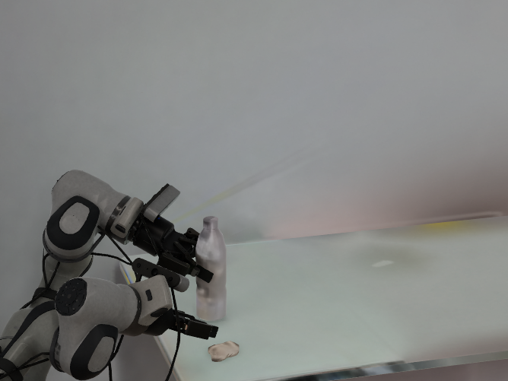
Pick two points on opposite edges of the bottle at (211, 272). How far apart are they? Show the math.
Actual span ~ 21.3 cm
Opposite edges: (211, 216), (211, 320)
Apparent span = 320 - 216 = 104 px
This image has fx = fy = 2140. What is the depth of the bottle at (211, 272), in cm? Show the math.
Distance = focal length * actual span / apparent span = 2140 * 21.3 / 104 = 438.3 cm
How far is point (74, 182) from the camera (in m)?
4.21
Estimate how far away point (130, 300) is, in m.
3.81
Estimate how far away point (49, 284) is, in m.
4.20
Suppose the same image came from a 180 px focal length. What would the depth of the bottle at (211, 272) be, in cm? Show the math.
Distance = focal length * actual span / apparent span = 180 * 21.3 / 104 = 36.9 cm
